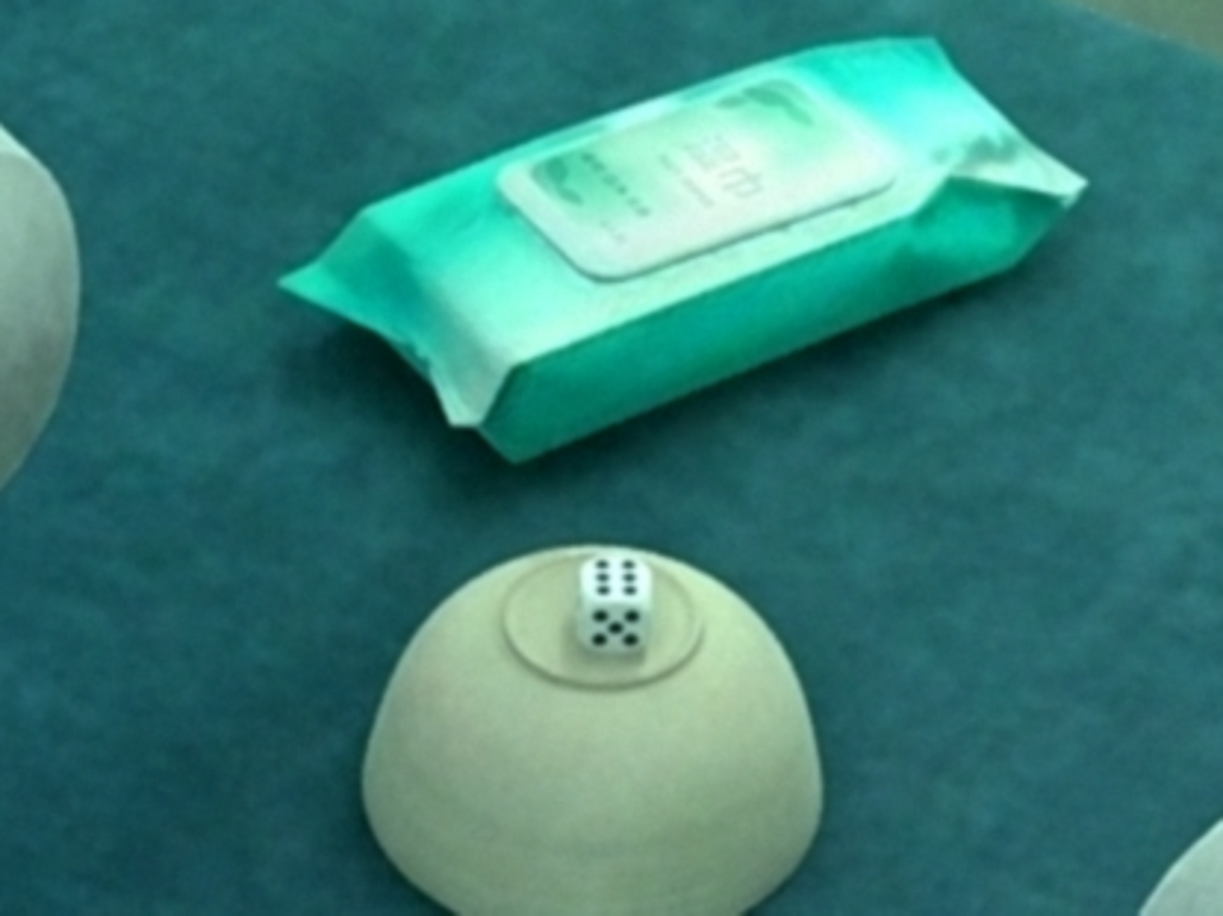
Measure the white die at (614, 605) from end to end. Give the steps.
Actual size ~ 2.4 cm
Opposite edges: (614, 556), (614, 653)
Size in pixels = 653 - 556 = 97 px
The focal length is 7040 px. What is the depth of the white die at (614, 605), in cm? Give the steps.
Depth = focal length * actual size / size in pixels = 7040 * 2.4 / 97 = 174.2 cm
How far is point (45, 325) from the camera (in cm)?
136.2
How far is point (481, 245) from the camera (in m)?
1.883
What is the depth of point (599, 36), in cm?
203.4
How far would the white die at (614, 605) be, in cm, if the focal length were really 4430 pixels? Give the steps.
Depth = focal length * actual size / size in pixels = 4430 * 2.4 / 97 = 109.6 cm
